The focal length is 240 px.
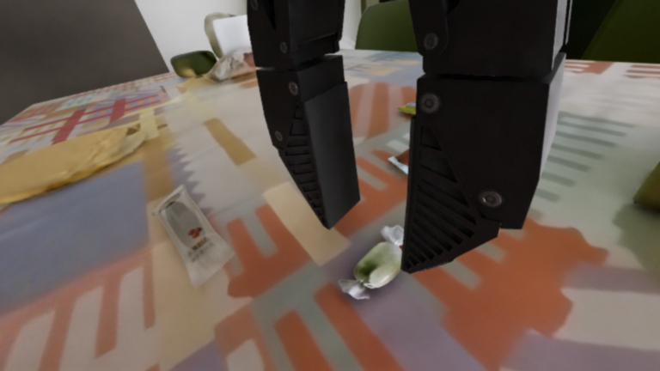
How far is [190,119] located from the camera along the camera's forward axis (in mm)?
422

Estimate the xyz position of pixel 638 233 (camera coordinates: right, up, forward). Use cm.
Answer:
(17.1, -2.6, 13.5)

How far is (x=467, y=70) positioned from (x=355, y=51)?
0.81 metres

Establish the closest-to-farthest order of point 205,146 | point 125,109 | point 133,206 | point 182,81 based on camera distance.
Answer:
point 133,206
point 205,146
point 125,109
point 182,81

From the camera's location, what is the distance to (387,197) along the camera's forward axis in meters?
0.19

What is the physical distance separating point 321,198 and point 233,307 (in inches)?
3.19

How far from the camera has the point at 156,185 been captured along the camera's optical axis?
25.4 cm

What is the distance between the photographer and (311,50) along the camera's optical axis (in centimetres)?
8.4

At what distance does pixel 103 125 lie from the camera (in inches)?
18.48

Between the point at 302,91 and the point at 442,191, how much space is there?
0.06 m

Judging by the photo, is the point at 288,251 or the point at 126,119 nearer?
the point at 288,251

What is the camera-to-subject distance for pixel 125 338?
5.04 inches

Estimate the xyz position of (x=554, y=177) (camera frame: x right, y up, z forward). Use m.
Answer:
(0.166, 0.006, 0.180)

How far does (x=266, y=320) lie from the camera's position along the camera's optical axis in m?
0.12

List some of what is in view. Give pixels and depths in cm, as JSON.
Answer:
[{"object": "twist wrapped candy", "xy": [378, 270], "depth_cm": 12.5}, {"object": "long snack packet", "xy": [190, 231], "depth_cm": 16.2}]

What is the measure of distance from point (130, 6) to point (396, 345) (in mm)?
2006

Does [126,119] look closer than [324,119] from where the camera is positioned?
No

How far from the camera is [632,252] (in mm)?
127
